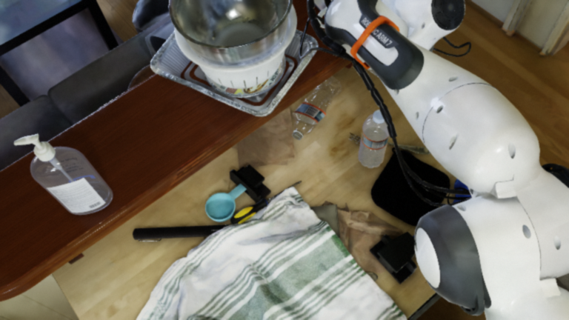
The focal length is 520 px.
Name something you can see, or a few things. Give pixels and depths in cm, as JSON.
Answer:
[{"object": "light blue measuring scoop", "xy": [249, 184], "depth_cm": 122.8}, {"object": "clear pump bottle", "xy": [92, 192], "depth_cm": 102.4}, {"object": "white colander", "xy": [259, 72], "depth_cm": 111.4}, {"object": "water bottle", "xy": [375, 139], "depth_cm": 116.0}]

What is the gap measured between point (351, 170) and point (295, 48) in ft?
1.09

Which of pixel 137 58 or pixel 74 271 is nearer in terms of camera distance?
pixel 74 271

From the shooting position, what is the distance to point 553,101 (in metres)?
2.44

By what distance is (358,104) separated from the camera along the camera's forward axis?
1382 millimetres

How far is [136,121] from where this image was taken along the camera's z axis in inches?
47.23

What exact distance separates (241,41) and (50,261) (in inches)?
24.63

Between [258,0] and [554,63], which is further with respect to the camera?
[554,63]

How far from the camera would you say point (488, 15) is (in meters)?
2.71

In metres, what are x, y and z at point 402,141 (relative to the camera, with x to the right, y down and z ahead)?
(0.303, -0.047, 1.321)

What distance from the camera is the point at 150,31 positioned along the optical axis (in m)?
2.17

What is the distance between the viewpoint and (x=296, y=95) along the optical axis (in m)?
1.23

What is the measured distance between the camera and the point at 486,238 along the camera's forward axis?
0.54 meters

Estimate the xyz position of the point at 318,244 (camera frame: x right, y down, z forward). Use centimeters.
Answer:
(7.8, 19.0, 116.2)

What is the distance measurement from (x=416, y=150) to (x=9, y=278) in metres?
0.96

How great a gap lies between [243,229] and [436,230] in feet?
2.28

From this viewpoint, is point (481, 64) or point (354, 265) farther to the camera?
point (481, 64)

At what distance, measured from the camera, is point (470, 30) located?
8.769 ft
